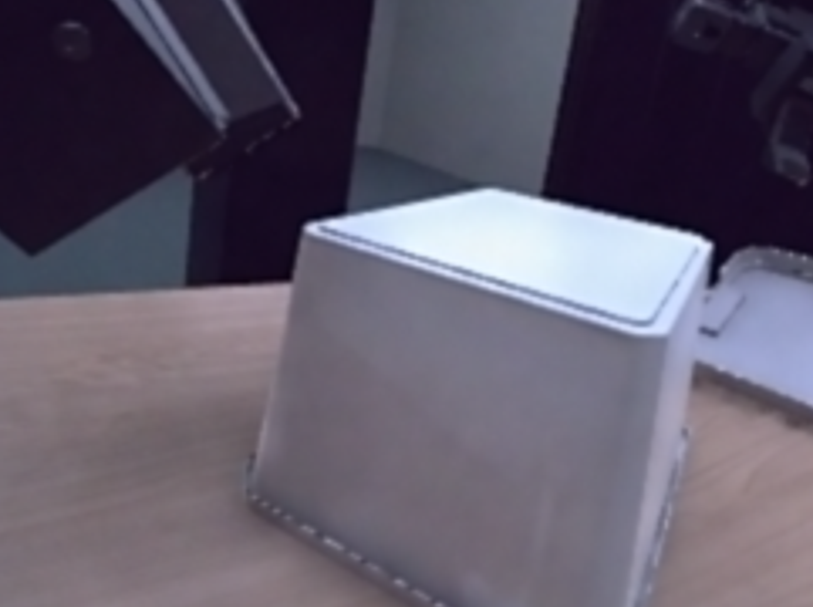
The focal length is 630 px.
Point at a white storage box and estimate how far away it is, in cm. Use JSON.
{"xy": [514, 487], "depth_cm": 22.0}
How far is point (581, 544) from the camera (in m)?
0.209
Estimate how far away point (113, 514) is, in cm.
26.3
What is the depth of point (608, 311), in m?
0.209
